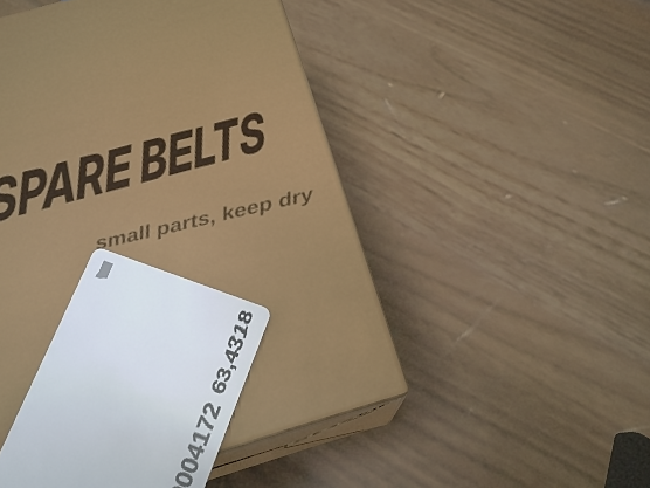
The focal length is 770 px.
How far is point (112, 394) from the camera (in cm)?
20.7
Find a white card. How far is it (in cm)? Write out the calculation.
Position in the image: (137, 337)
Edges: (40, 365), (224, 435)
Size in pixels = √((224 − 40)² + (435 − 365)²) = 197 px
Real size ≈ 5.4 cm
Distance from the camera = focal length × real size / size in pixels = 770 × 5.4 / 197 = 21.1 cm
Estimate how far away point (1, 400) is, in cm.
21.0
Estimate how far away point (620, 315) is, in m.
0.296
